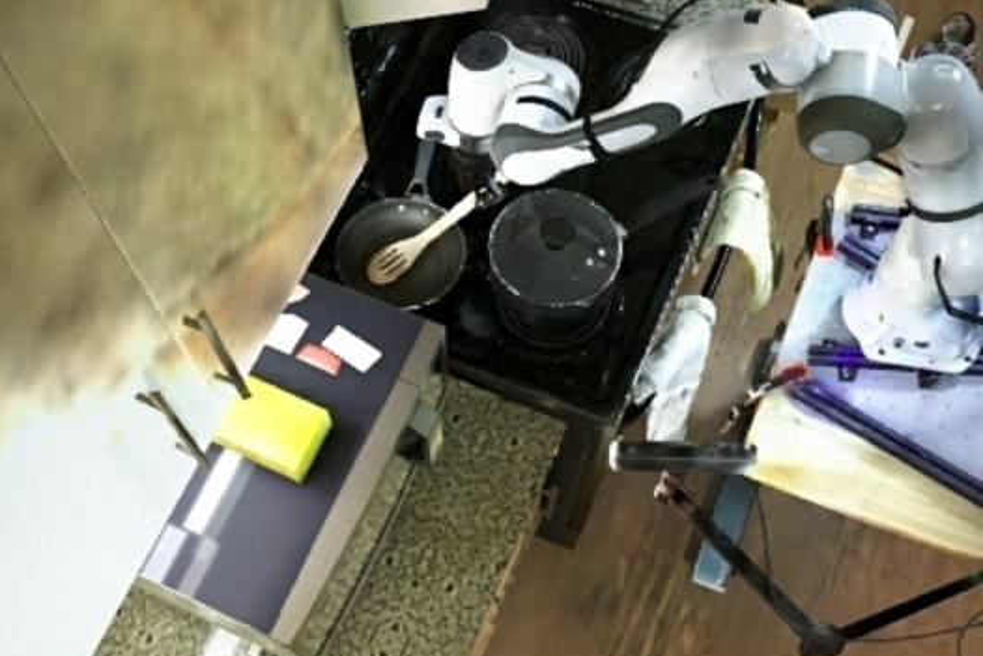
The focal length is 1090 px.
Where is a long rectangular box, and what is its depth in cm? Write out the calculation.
Pixel: (313, 537)
Opposite edges: (223, 629), (401, 308)
Size in pixels = √((401 − 223)² + (629 − 308)²) = 367 px
Actual size ≈ 49.7 cm
Depth = focal length × actual size ÷ size in pixels = 1090 × 49.7 ÷ 367 = 147.6 cm
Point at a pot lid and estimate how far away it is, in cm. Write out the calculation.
Pixel: (541, 253)
Opposite edges: (488, 247), (619, 247)
Size in pixels = 619 − 488 = 131 px
Actual size ≈ 20.3 cm
Depth = focal length × actual size ÷ size in pixels = 1090 × 20.3 ÷ 131 = 168.9 cm
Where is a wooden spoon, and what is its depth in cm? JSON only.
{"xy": [417, 243], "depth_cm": 179.6}
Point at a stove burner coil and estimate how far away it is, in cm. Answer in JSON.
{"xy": [569, 32], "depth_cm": 197.5}
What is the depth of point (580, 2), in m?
2.01
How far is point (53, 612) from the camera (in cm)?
97.2
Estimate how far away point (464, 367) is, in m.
1.76
